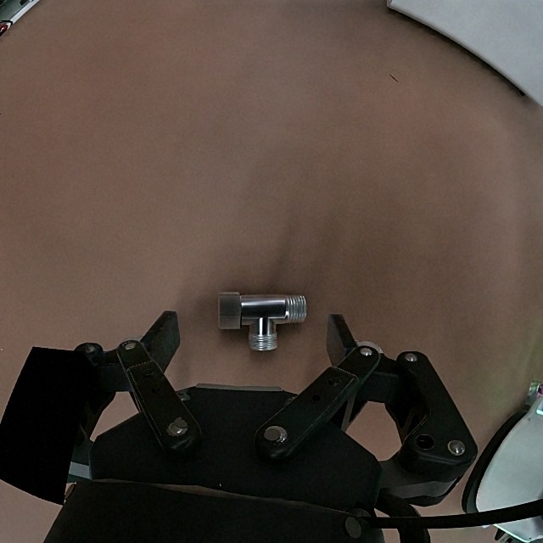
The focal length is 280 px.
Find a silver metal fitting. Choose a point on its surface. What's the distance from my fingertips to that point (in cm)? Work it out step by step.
Where the fingertips would meet: pixel (255, 320), depth ~ 16.4 cm
Silver metal fitting: pixel (261, 316), depth ~ 17.7 cm
Ahead = object depth - fingertip depth = 17.7 - 16.4 = 1.3 cm
Right of the fingertips ~ 0.3 cm
Down from the fingertips ~ 0.0 cm
Straight-line distance = sqrt(ahead**2 + right**2 + down**2) = sqrt(1.3**2 + 0.3**2 + 0.0**2) = 1.3 cm
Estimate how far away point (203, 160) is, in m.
0.208
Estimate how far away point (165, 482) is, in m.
0.051
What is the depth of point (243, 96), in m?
0.220
